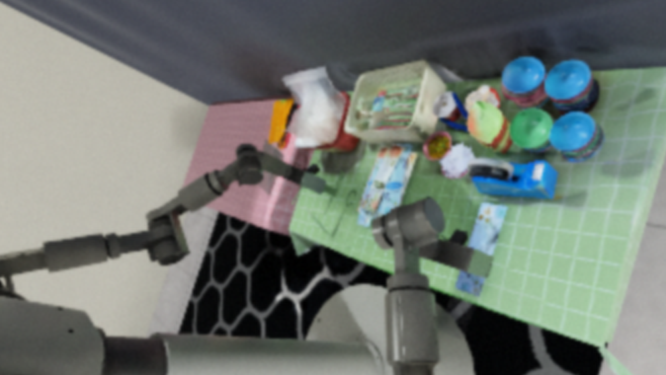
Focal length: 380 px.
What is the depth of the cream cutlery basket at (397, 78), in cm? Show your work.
True size ≈ 21.5 cm
Edge pixels: (394, 65), (394, 141)
Apparent size = 141 - 65 = 76 px
Distance = focal length * true size / apparent size = 380 * 21.5 / 76 = 107.5 cm
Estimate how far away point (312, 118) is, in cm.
114.2
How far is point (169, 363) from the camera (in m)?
0.68
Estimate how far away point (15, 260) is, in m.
0.85
